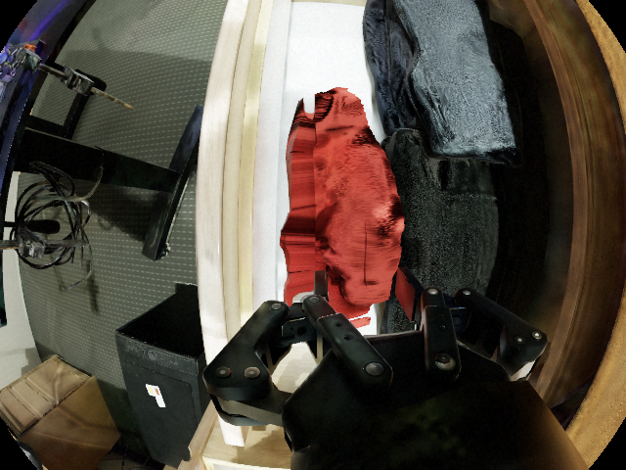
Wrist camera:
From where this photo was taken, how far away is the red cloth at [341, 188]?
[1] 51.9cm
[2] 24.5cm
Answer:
[2]
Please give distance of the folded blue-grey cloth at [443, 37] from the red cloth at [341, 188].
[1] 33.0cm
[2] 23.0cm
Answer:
[2]
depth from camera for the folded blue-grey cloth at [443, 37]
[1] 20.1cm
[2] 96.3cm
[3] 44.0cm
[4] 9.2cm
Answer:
[1]
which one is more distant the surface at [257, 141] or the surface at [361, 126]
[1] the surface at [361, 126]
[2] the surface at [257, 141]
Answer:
[1]
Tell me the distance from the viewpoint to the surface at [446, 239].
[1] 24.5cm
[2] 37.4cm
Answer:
[1]
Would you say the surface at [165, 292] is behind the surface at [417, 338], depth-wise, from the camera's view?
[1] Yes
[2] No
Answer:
[1]
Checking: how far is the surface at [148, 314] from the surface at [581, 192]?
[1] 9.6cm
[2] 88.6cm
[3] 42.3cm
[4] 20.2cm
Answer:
[2]
